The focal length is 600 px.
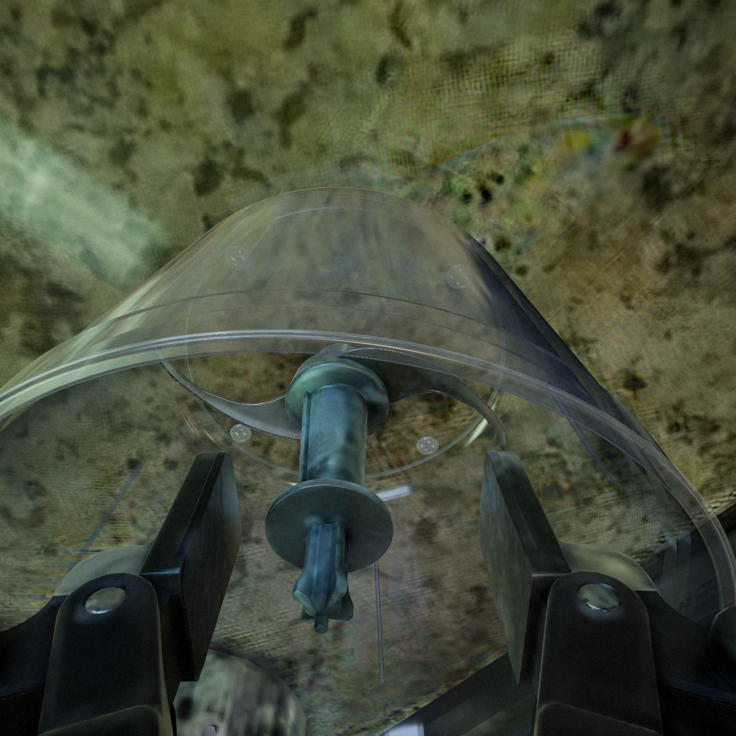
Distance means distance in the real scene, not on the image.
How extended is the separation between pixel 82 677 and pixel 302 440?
0.084m

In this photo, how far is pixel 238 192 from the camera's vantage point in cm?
16.2

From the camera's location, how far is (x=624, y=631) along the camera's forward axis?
7.2 cm

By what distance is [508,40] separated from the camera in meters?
0.143

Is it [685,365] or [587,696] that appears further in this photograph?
[685,365]

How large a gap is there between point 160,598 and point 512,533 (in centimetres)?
5.4

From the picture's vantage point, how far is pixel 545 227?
0.550 ft

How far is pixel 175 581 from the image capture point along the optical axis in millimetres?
86

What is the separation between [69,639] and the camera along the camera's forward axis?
0.071 meters

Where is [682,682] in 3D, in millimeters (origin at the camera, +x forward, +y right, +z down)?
(72, 38, 38)

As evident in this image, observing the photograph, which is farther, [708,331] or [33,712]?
[708,331]

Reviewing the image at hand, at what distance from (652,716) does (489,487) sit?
0.056m

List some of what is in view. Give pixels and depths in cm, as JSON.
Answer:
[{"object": "food processor blades", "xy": [311, 521], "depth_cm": 12.6}]

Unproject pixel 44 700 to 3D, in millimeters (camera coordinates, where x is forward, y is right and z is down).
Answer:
(64, -34, 35)

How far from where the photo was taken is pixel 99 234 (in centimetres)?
16.8

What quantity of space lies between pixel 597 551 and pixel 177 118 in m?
0.137

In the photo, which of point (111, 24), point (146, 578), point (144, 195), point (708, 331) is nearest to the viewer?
point (146, 578)

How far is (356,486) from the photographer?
0.123m
